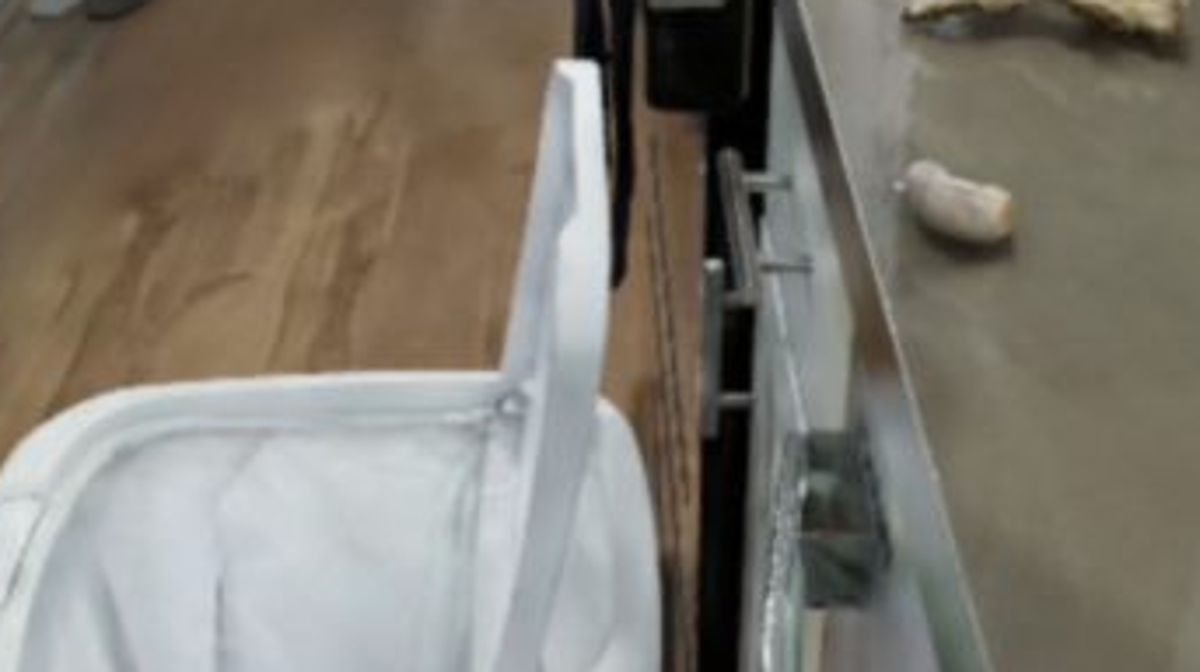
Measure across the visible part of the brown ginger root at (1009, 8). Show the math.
Actual size ≈ 10.8 cm
Edges: (906, 8), (1185, 8)
Size in the image = 1185 − 906 = 279 px
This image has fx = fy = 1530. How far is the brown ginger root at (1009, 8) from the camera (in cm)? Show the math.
Distance from the camera = focal length × actual size / size in the image = 1530 × 10.8 / 279 = 59.2 cm
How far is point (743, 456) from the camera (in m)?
1.009
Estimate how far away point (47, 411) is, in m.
1.877
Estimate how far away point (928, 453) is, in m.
0.397
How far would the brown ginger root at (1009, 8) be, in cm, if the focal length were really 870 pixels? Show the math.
Distance from the camera = focal length × actual size / size in the image = 870 × 10.8 / 279 = 33.7 cm
